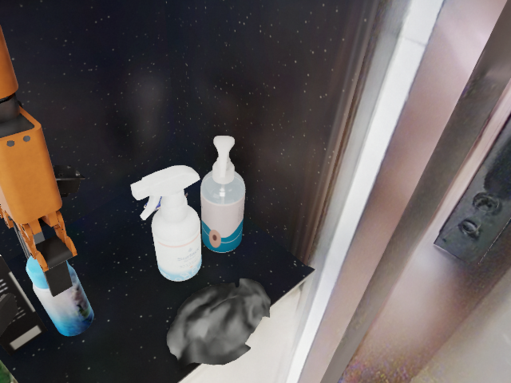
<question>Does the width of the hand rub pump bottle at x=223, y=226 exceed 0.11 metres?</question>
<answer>No.</answer>
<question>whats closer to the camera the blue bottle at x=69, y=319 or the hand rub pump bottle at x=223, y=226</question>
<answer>blue bottle</answer>
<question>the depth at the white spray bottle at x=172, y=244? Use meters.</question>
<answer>0.498</answer>
